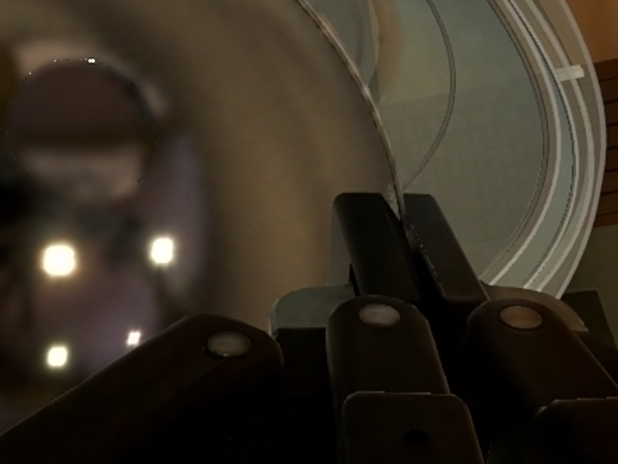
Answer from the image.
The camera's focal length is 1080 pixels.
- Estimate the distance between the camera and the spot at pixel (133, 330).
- ~8.5 inches
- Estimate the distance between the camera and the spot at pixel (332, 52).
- ~6.5 inches
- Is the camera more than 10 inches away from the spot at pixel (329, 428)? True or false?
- false
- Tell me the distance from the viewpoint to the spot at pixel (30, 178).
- ~8.5 inches
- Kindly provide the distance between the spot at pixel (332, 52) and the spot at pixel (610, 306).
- ~34.9 inches
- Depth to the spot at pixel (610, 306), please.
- ~39.6 inches
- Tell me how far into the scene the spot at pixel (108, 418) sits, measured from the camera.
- ~4.1 inches
